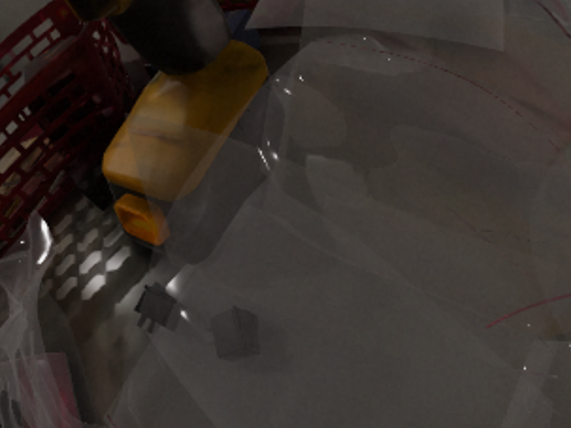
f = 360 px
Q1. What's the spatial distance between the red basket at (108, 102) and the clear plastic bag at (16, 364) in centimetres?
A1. The distance is about 16.9 cm.

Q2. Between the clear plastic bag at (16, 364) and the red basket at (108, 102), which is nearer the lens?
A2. The clear plastic bag is in front.

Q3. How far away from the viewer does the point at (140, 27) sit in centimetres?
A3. Maybe 11.9 cm.

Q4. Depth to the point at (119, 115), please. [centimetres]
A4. Estimated at 22.5 cm.

